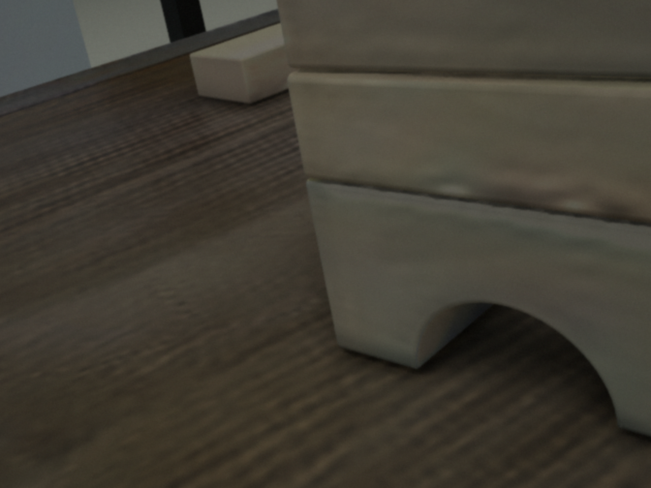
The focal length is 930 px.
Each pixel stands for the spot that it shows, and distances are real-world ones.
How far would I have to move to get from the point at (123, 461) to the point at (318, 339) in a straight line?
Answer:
1.5 inches
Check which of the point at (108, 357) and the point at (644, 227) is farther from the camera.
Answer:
the point at (108, 357)
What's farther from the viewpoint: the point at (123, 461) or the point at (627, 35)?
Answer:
the point at (123, 461)
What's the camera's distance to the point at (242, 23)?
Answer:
17.5 inches
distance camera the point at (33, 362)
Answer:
6.3 inches
